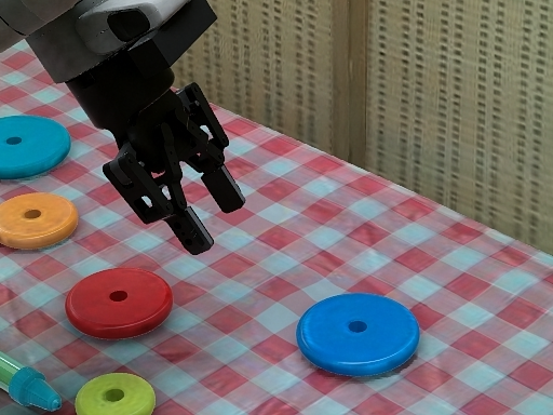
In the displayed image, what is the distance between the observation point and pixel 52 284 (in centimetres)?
147.6

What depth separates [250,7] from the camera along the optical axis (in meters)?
2.182

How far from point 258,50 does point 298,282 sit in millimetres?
792

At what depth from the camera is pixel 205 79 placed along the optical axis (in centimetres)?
233.8

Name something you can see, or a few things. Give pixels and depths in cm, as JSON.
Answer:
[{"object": "blue disc", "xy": [377, 332], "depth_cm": 137.2}, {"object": "orange disc", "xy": [21, 217], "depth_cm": 154.7}, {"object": "green toy water pump", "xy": [27, 379], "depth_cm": 131.0}, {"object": "red disc", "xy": [140, 295], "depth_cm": 143.0}]

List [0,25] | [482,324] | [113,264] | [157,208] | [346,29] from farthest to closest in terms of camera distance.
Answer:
[346,29] > [113,264] > [482,324] > [157,208] > [0,25]

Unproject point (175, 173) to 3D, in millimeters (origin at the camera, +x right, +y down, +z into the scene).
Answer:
(-78, -26, 1216)

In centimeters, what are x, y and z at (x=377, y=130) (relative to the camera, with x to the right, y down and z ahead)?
(13.1, -10.0, 204.1)

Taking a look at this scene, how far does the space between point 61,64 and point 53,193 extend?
44.0cm

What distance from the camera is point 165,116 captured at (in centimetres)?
124.1

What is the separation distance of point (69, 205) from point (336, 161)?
285 mm

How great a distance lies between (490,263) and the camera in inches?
58.27

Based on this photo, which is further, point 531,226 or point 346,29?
point 346,29

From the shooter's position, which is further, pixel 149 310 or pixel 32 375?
pixel 149 310

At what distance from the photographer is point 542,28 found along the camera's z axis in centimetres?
174.4

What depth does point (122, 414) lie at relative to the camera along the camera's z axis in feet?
4.235

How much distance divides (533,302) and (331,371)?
20.9cm

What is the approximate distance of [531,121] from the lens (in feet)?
5.945
